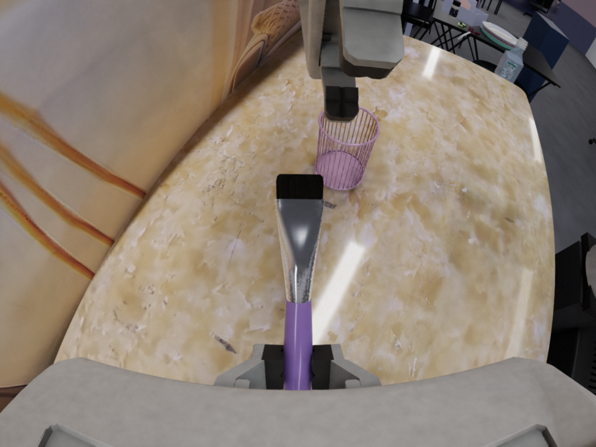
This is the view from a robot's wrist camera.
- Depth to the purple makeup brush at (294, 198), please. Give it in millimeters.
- about 116mm
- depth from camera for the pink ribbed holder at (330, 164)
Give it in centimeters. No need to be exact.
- about 42cm
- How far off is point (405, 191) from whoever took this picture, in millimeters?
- about 400mm
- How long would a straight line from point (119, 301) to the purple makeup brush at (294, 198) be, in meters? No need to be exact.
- about 0.34m
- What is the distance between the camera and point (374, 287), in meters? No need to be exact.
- about 0.33m
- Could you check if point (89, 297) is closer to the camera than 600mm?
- yes
